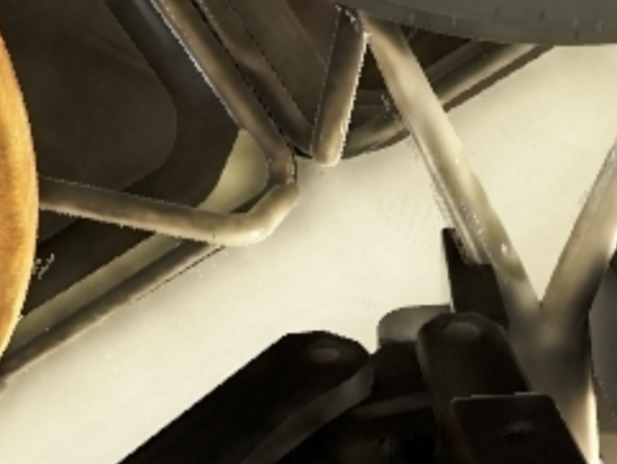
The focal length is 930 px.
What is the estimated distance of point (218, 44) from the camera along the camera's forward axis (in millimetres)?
230

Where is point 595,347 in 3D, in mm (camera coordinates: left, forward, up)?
(-49, 155, -20)

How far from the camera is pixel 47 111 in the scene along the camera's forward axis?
265 millimetres

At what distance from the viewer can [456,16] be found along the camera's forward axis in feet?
0.471

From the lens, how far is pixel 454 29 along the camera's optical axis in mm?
144

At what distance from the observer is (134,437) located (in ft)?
0.904

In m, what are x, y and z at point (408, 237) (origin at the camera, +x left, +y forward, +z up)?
(-0.027, 0.250, -0.001)

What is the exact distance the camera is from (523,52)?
0.225 meters

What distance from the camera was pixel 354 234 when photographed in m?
0.251

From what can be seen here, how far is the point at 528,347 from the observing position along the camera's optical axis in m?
0.146

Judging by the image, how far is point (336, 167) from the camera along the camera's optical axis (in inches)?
9.62

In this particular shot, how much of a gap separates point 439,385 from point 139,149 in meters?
0.176

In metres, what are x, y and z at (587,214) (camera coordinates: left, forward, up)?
(-0.045, 0.146, 0.003)
